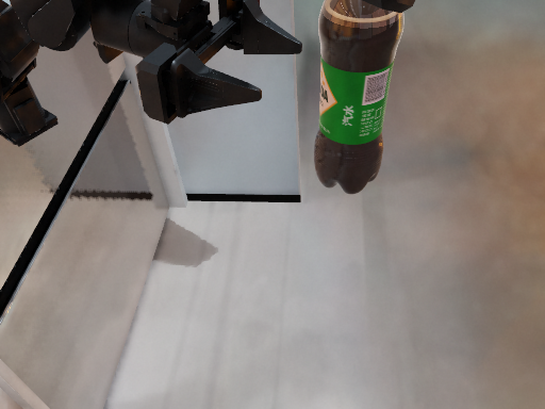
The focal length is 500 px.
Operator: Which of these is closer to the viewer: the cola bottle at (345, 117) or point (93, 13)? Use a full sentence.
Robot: For the cola bottle at (345, 117) versus point (93, 13), closer to the camera is the cola bottle at (345, 117).
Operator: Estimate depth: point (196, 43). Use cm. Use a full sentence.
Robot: Point (196, 43) lies at roughly 47.6 centimetres from the camera.
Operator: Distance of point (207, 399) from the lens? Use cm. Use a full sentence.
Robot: The depth of point (207, 399) is 123.6 centimetres.
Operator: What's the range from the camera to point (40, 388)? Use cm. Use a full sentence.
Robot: The camera sees point (40, 388) at a depth of 95.7 centimetres.
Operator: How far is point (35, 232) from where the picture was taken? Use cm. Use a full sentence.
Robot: The estimated depth of point (35, 232) from the camera is 95.9 centimetres.
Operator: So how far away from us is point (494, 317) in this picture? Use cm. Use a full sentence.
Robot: In camera coordinates, point (494, 317) has a depth of 133.5 centimetres.
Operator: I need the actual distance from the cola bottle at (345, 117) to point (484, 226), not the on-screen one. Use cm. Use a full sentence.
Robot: distance from the cola bottle at (345, 117) to point (484, 226) is roughly 128.7 centimetres
